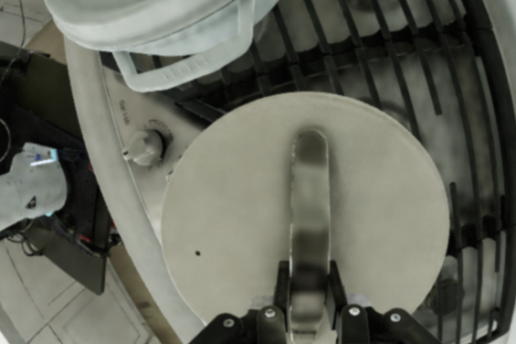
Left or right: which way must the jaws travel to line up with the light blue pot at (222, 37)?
Pretty sure it's left.

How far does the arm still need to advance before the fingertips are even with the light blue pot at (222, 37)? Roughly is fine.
Something like 5 inches.

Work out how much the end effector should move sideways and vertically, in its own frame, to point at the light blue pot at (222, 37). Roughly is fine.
You'd move 3 inches to the left and 6 inches up.

